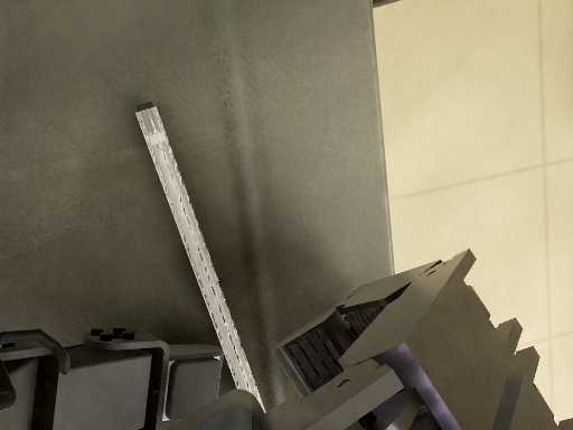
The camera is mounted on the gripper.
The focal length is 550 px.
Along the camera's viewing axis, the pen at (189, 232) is 0.184 m out.
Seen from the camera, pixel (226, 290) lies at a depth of 0.198 m.
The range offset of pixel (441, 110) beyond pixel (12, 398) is 0.796 m.
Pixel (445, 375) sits 0.104 m from the camera.
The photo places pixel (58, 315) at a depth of 0.190 m.
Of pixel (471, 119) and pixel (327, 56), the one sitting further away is pixel (471, 119).
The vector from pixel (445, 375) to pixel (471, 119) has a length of 0.896 m.
